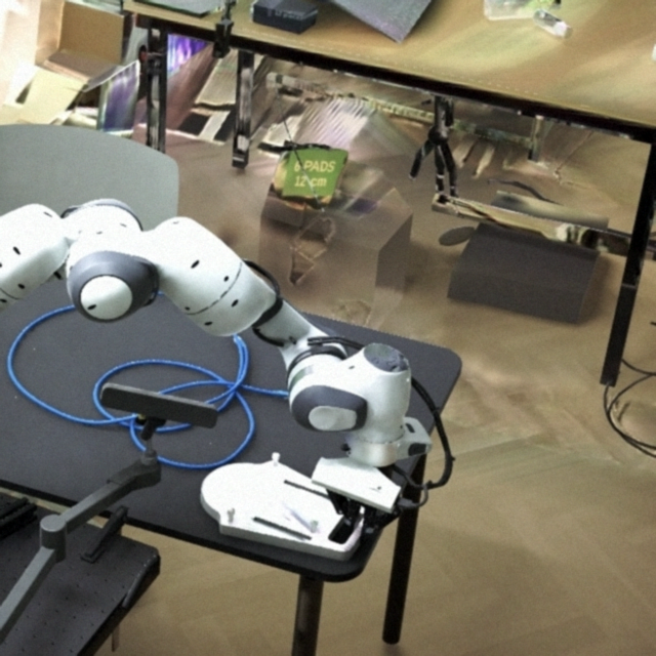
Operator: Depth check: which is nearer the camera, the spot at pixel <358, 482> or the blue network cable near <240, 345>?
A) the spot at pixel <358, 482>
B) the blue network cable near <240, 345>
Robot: A)
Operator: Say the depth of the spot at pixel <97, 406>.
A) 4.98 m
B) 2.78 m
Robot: B)
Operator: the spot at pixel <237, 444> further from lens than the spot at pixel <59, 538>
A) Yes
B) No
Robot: A)
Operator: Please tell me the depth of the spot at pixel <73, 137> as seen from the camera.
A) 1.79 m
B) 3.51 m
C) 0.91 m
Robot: B)
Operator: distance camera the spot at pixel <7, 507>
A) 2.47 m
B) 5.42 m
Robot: A)
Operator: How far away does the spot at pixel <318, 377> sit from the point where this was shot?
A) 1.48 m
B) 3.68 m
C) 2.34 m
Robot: C)
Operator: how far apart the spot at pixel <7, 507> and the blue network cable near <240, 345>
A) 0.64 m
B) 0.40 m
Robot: A)
